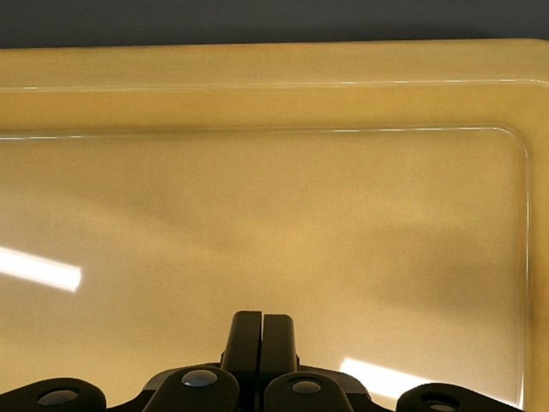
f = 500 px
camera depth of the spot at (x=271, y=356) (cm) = 9
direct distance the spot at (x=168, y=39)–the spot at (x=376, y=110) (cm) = 8
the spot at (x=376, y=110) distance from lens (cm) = 18
